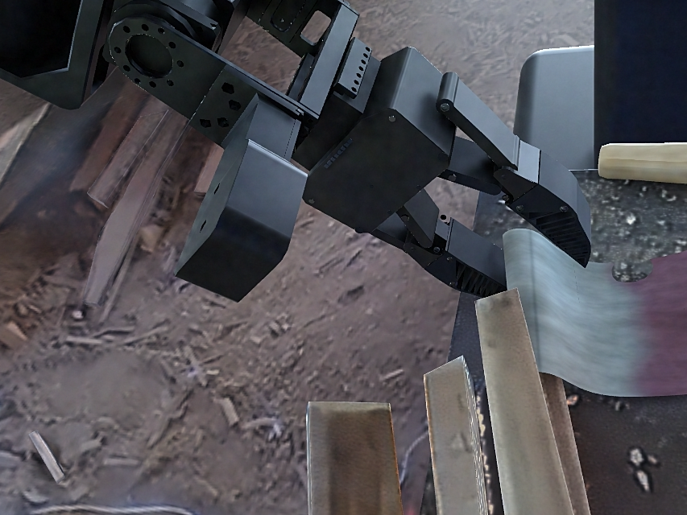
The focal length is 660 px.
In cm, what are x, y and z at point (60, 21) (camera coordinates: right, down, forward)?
(-13.6, -11.4, 32.3)

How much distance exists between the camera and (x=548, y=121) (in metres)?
1.173

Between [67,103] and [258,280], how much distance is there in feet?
0.504

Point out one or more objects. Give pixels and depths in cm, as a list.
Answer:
- sandpaper sheet (628,339): 37.6 cm
- squared wooden stick (465,460): 33.5 cm

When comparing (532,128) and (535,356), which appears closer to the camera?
(535,356)

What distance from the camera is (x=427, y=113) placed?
0.309 metres

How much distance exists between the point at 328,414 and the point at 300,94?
17.9cm

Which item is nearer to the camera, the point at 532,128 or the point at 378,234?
the point at 378,234

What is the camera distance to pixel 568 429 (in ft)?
1.089

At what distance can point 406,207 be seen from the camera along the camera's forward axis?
1.160 ft

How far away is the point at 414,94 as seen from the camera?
308 millimetres

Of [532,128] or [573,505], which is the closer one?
[573,505]

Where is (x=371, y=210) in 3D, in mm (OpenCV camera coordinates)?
(15, -25, 343)

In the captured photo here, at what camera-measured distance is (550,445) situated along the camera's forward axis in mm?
295

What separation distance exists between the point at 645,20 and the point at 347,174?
623 mm

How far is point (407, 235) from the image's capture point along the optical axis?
0.379 metres

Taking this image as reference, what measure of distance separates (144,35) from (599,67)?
0.734m

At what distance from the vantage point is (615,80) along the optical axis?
0.856m
